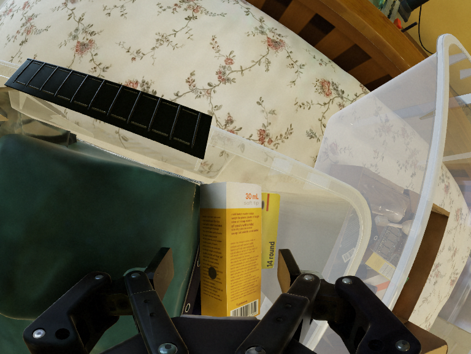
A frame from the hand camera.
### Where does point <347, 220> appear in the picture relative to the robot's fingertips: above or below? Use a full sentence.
In the picture, point <347, 220> is above the robot's fingertips.

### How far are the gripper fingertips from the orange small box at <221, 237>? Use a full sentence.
The distance from the fingertips to the orange small box at <221, 237> is 49 mm.

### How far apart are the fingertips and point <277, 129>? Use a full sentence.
The Euclidean distance from the gripper fingertips to point <277, 129> is 275 mm.

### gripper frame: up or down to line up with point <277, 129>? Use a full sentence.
In the gripper frame, pointing straight at point <277, 129> requires the gripper to move up.

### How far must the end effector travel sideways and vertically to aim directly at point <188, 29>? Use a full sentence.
In the wrist camera view, aligning the jaws with point <188, 29> takes a move of 70 mm to the left and 272 mm up.

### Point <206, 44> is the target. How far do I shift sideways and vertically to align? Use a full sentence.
Centering the claw on point <206, 44> means moving it 40 mm to the left and 243 mm up.

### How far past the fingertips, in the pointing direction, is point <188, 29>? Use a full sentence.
The gripper's remaining advance to be level with point <188, 29> is 226 mm.

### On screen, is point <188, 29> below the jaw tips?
No.

